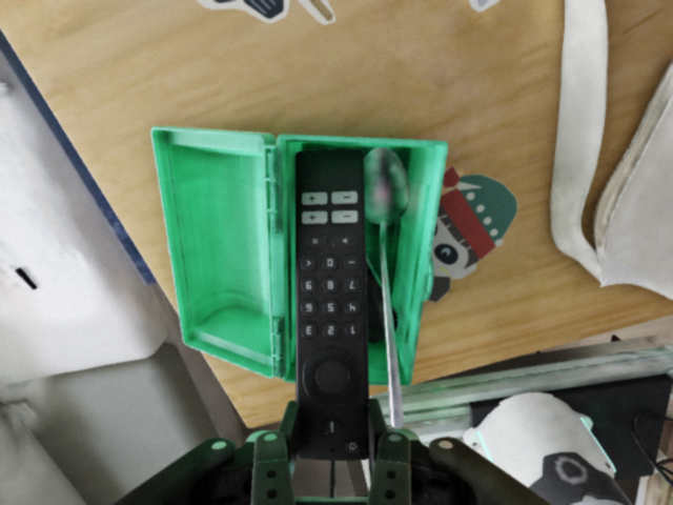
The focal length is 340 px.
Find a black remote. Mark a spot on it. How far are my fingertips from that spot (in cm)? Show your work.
Where the fingertips would meet: at (333, 417), depth ≈ 17.9 cm
Black remote: at (333, 417), depth ≈ 16.9 cm
Ahead = object depth − fingertip depth = 16.9 − 17.9 = -1.0 cm
Right of the fingertips ≈ 0.0 cm
Down from the fingertips ≈ -0.5 cm
Total distance = √(ahead² + right² + down²) = √((-1.0)² + 0.0² + (-0.5)²) = 1.1 cm
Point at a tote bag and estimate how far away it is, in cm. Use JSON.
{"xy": [618, 223], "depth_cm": 20.6}
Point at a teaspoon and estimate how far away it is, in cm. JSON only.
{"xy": [389, 193], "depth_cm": 21.3}
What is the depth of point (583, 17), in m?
0.174
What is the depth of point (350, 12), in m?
0.184
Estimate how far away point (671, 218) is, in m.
0.219
